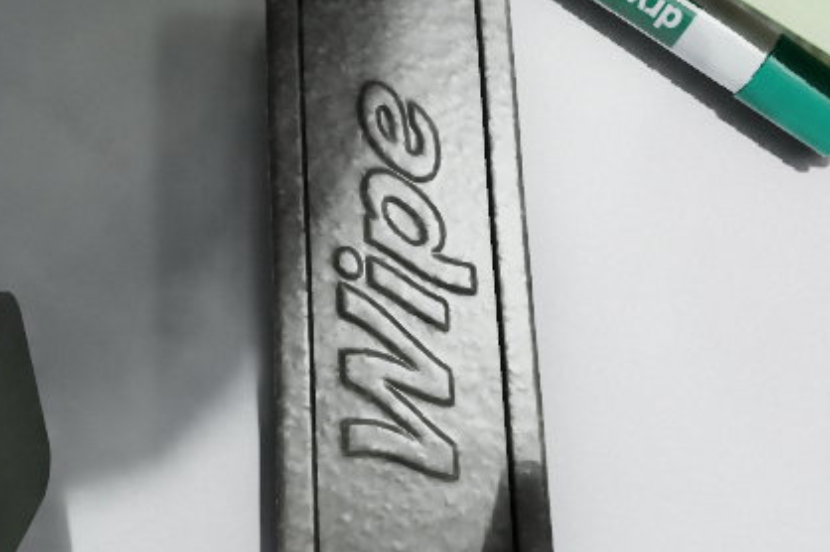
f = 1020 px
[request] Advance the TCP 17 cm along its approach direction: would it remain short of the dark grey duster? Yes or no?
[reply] no
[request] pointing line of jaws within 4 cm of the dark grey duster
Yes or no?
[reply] yes
